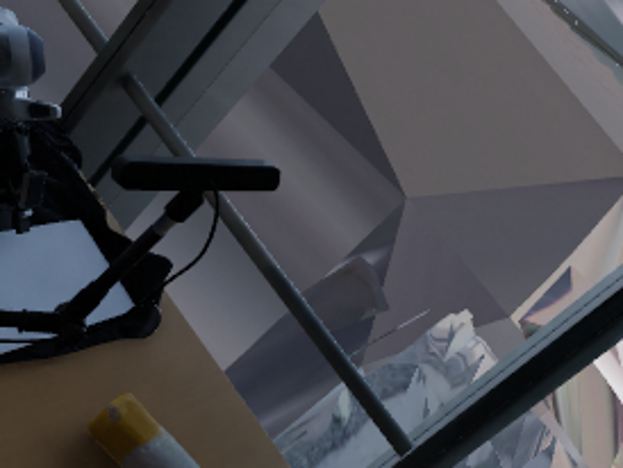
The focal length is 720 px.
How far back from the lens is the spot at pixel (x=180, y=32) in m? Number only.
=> 1.56
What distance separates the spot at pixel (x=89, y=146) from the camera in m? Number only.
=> 1.73
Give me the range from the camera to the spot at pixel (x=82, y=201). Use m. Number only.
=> 1.46
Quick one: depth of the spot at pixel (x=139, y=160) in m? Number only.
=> 0.75
